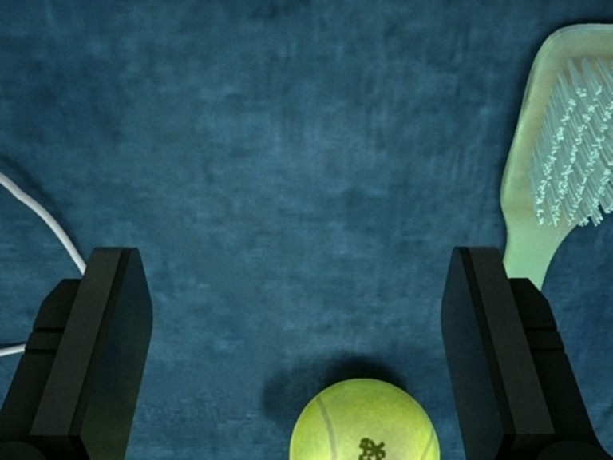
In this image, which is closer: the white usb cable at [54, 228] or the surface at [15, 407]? It looks like the surface at [15, 407] is nearer.
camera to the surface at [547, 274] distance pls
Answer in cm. It's roughly 26.8 centimetres from the lens.
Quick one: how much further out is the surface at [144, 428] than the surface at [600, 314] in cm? 6.3 centimetres, approximately.
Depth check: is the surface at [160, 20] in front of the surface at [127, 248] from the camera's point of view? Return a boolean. False
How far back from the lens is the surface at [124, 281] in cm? That's 10.9 centimetres.
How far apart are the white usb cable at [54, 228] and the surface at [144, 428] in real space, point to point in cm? Around 14.6 centimetres, point to point.
